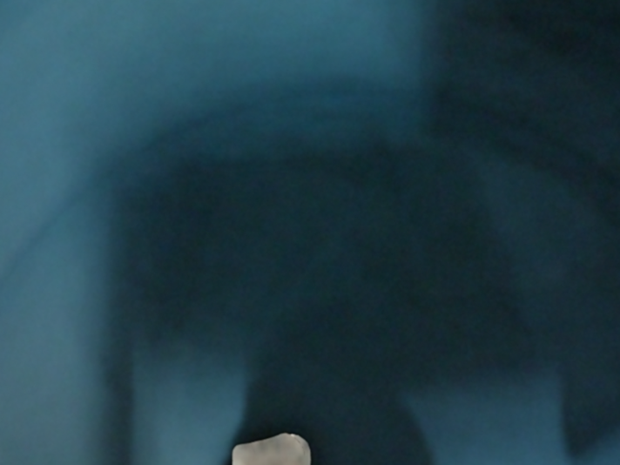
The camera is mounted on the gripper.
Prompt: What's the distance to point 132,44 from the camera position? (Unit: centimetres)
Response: 10.6 cm

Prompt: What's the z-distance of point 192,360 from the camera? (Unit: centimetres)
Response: 10.9 cm

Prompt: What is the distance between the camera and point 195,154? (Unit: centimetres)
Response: 10.9 cm

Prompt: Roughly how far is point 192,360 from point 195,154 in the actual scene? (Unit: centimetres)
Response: 2.8 cm

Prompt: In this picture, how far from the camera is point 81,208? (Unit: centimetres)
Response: 10.7 cm

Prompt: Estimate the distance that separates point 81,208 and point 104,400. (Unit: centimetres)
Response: 2.6 cm

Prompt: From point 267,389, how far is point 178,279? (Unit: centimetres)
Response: 2.0 cm

